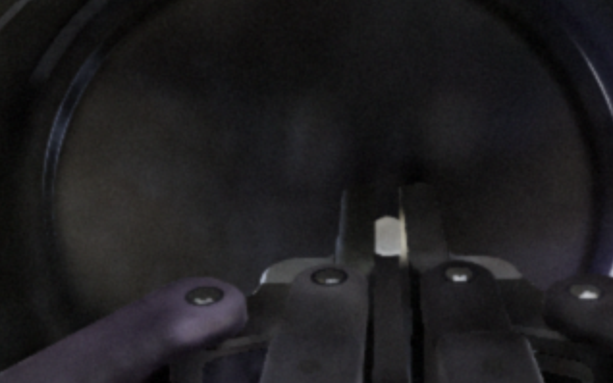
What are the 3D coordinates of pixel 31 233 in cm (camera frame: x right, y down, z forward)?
(-5.8, 0.9, 20.7)

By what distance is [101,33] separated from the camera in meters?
0.187

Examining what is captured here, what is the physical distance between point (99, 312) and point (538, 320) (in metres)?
0.106

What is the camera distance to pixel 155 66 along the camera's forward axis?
0.615ft

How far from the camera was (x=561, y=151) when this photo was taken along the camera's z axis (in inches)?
7.56

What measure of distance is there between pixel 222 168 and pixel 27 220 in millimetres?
43

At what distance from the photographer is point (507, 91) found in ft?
0.614

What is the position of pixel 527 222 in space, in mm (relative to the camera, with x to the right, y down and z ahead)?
(46, 7, 199)

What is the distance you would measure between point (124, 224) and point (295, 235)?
0.117ft

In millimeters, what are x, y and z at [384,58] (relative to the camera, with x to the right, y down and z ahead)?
(15, -26, 185)

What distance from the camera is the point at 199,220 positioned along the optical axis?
0.202 m

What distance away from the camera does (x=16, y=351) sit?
20.5cm

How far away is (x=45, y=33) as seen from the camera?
0.178 meters

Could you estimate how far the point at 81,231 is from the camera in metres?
0.204

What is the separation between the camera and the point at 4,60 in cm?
17.0

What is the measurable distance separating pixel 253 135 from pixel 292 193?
15 mm
